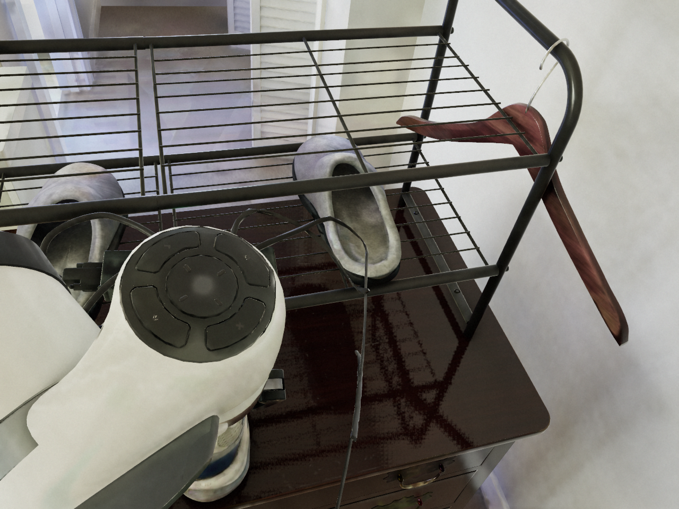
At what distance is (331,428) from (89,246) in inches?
14.15

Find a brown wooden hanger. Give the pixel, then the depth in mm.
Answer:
(591, 266), 577 mm

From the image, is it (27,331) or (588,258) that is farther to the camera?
(588,258)

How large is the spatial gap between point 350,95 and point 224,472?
1308mm

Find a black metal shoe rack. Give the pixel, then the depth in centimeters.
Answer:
(162, 200), 47.0 centimeters

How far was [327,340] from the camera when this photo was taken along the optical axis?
0.770 metres

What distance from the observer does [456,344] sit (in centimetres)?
78.7

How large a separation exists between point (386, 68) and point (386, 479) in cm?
124.2

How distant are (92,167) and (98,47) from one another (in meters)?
0.139

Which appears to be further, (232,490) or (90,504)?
(232,490)

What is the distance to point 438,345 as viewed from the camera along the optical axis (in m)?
0.783

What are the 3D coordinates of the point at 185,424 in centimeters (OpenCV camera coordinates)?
(-7.2, 8.0, 25.8)

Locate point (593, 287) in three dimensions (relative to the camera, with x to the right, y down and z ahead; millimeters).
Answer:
(268, 34, 581)

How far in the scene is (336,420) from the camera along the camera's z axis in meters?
0.691

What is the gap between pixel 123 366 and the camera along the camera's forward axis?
23.1cm

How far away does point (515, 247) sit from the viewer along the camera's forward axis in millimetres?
658

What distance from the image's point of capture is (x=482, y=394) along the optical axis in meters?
0.737

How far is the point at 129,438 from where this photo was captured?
0.236m
